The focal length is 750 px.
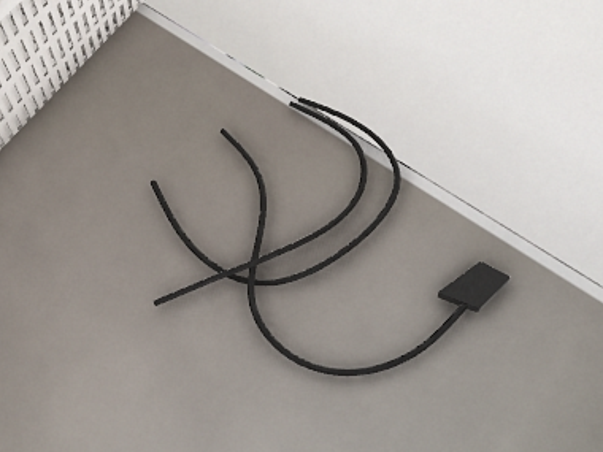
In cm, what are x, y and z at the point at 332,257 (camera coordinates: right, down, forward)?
(1.7, 1.7, 40.4)

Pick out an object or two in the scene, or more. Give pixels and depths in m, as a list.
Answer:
- black cable (297,245): 0.408 m

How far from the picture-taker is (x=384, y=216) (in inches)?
16.37

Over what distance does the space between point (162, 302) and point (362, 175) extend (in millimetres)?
134

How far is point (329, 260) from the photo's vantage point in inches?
15.89

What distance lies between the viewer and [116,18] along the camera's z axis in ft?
1.615

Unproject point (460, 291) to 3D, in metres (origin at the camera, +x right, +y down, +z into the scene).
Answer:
(0.083, 0.034, 0.391)

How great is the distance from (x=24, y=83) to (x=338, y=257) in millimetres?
217

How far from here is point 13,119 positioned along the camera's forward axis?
45.9cm

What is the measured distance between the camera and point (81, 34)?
0.466m

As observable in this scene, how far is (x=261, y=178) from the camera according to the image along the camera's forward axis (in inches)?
17.11

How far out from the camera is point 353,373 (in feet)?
1.238

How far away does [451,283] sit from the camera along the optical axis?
1.292ft
